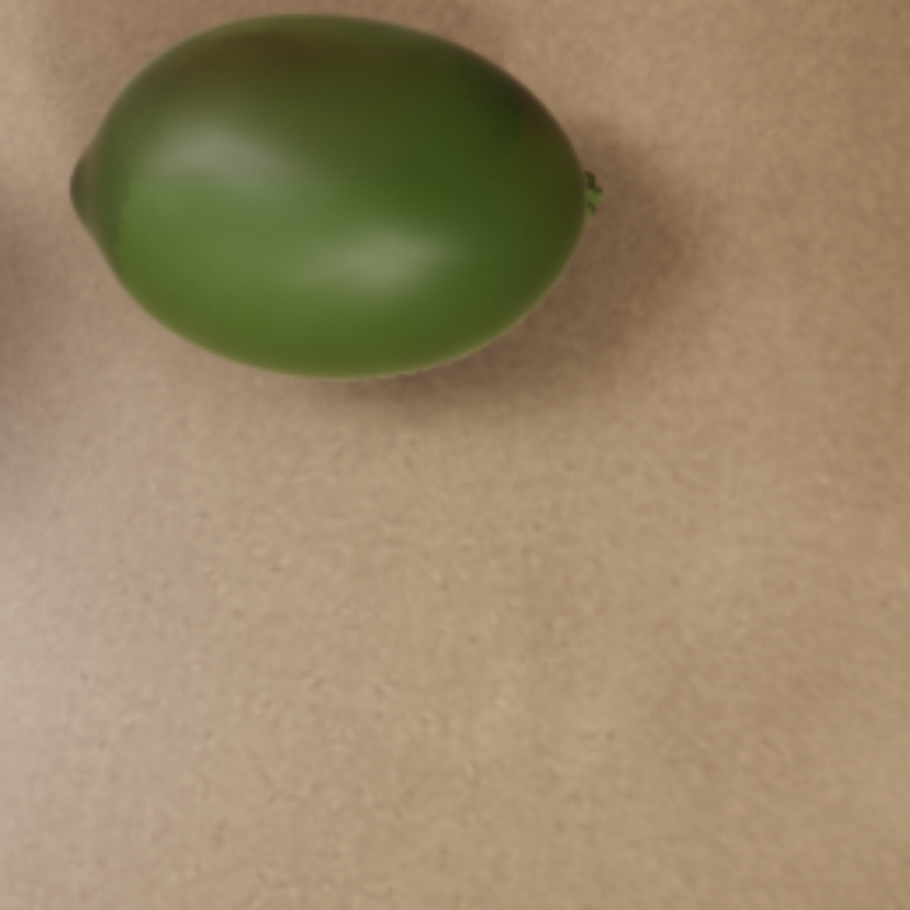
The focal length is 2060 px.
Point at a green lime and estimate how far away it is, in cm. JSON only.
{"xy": [302, 253], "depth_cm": 30.1}
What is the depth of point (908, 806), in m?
0.337
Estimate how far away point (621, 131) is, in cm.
36.1
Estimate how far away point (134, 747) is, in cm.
34.1
